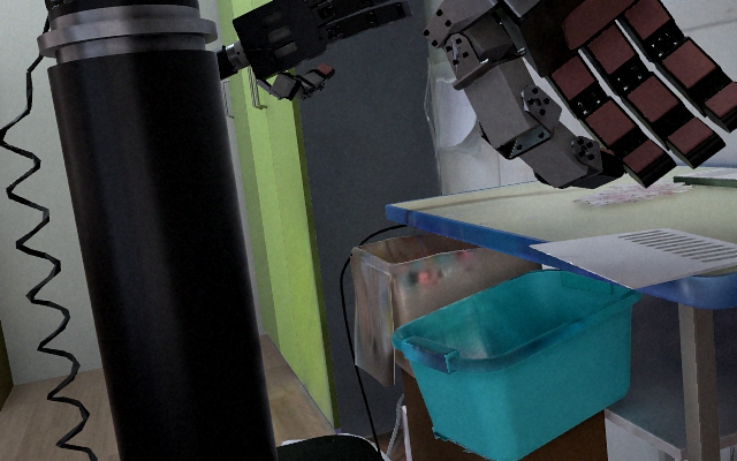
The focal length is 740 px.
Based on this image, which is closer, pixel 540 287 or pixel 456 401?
pixel 456 401

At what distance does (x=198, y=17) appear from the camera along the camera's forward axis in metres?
0.753

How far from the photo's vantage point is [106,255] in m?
0.717

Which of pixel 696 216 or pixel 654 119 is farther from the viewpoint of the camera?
pixel 696 216

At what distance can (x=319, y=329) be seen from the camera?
2015 millimetres

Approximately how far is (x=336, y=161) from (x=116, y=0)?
1.278 meters

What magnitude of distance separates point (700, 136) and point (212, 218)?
0.451m

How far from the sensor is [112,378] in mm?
752

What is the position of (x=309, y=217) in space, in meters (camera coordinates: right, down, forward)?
(-0.157, -0.035, 1.946)

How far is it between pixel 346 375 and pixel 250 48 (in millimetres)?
1075

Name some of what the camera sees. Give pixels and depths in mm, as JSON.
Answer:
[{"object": "wardrobe", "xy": [283, 144], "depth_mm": 2092}, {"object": "white slotted panel", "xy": [643, 254], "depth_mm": 558}, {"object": "teal plastic bin", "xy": [530, 368], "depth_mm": 612}, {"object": "smartphone", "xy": [723, 178], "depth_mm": 861}]

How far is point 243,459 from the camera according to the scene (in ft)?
2.520

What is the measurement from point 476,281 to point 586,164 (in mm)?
394

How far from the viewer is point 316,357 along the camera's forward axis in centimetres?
212.7

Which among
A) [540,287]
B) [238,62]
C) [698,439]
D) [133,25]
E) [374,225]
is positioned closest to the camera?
[698,439]

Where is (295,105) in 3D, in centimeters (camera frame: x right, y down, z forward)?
(-18.9, -32.3, 190.3)

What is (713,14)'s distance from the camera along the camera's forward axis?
1.015 metres

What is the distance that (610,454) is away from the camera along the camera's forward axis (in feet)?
4.720
